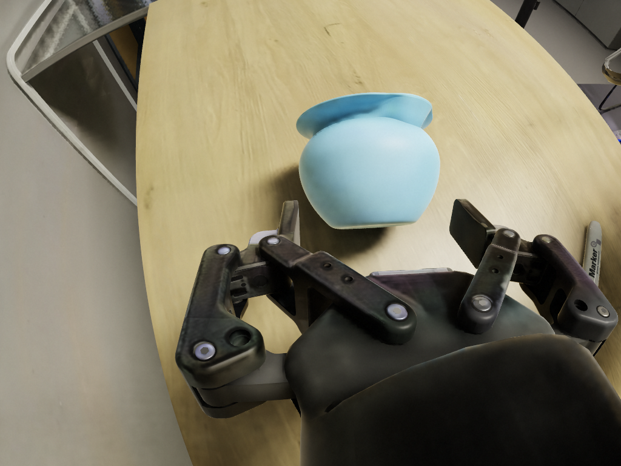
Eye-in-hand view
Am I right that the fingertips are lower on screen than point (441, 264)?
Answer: no
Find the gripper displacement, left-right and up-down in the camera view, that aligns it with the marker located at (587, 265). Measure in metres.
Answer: right by 0.24, down by 0.06
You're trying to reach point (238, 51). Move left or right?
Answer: left
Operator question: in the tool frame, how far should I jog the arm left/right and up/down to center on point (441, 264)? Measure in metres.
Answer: right by 0.07, down by 0.07
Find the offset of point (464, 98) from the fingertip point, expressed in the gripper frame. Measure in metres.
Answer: right by 0.14, up by 0.06, forward by 0.19
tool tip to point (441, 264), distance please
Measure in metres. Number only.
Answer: 0.10
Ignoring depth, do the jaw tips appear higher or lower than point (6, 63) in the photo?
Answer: lower
